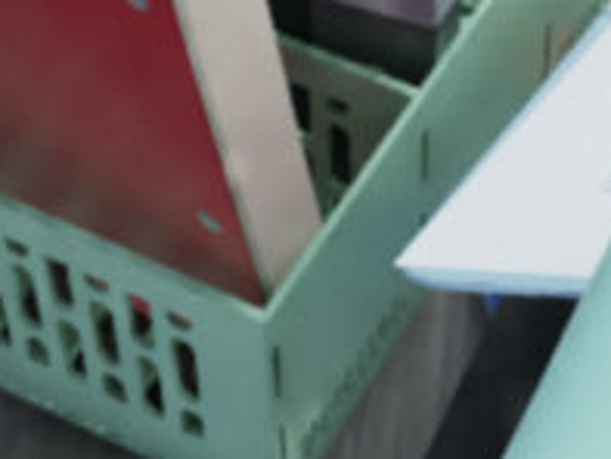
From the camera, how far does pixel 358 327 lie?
59.5cm

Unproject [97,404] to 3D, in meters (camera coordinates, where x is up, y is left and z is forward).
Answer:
(-0.047, 0.056, 0.605)

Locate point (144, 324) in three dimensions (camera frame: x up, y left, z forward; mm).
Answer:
(-27, 46, 641)

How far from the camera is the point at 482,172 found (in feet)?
1.477

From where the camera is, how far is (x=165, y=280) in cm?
53.7

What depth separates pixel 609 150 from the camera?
1.485 ft

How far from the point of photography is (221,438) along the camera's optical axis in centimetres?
58.3

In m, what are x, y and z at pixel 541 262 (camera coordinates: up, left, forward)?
(-0.006, -0.043, 0.406)

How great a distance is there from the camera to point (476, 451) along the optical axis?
0.571 meters

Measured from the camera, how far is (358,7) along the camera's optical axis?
571 millimetres

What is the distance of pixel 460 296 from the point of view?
25.35 inches

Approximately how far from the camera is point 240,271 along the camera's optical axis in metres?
0.537
